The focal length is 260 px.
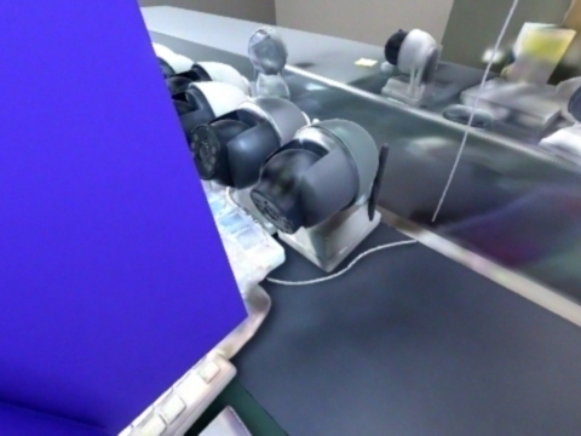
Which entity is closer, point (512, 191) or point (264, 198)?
point (264, 198)

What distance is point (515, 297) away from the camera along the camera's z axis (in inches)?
12.64

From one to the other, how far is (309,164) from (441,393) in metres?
0.278

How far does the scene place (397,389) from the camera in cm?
26.2

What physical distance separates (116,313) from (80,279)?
0.030 meters

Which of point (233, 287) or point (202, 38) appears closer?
point (233, 287)

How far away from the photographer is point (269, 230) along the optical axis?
422mm

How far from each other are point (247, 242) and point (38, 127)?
29.8cm

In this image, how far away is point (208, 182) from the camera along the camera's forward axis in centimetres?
46.5

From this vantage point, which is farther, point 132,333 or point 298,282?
point 298,282

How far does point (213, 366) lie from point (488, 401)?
0.285 meters

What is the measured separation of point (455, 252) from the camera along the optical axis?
38.1 cm

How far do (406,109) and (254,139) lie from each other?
2.093 feet

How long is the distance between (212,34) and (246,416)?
1910 mm

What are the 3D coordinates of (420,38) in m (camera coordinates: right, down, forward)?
(0.383, -0.524, 0.713)

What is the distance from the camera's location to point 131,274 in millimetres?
132

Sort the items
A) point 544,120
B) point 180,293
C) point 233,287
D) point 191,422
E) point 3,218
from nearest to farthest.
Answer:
point 3,218 → point 180,293 → point 233,287 → point 191,422 → point 544,120

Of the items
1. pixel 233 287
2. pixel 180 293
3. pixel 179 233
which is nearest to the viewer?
pixel 179 233

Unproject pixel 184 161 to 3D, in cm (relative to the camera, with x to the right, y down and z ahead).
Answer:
(-4.6, -2.5, 12.2)

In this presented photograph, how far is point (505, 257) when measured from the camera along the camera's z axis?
0.369 metres

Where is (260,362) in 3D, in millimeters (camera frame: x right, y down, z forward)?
(-30, 161, 295)

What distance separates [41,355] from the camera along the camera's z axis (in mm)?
122

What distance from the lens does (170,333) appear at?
173 millimetres
